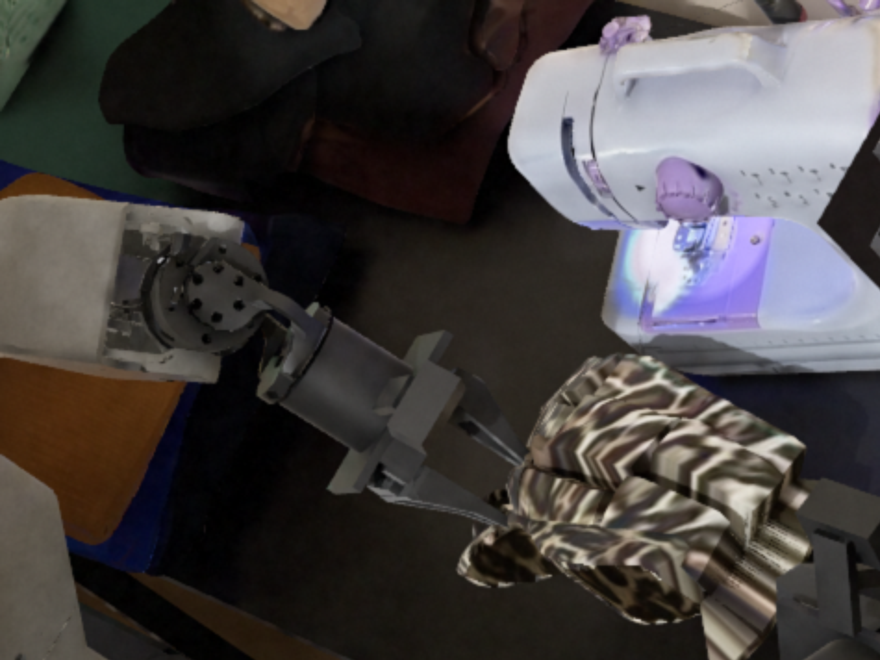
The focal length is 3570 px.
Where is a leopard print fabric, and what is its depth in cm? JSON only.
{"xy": [599, 510], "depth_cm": 195.4}
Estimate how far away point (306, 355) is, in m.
1.951
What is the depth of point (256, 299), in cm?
194.2
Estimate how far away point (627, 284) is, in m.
2.100
